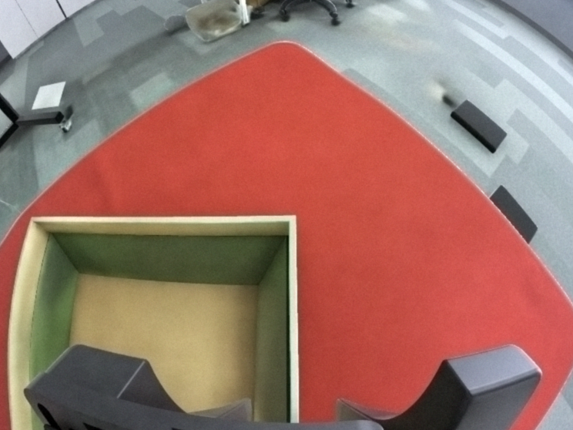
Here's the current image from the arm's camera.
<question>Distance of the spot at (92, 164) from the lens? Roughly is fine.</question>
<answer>32 cm.</answer>
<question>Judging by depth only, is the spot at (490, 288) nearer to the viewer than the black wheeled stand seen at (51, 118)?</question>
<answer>Yes.</answer>
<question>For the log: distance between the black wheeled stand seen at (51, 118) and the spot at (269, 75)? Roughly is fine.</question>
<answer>174 cm.</answer>
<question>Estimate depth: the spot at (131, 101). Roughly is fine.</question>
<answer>148 cm.</answer>
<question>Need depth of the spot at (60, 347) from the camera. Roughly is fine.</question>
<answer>21 cm.</answer>
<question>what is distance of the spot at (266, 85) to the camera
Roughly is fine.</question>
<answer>35 cm.</answer>
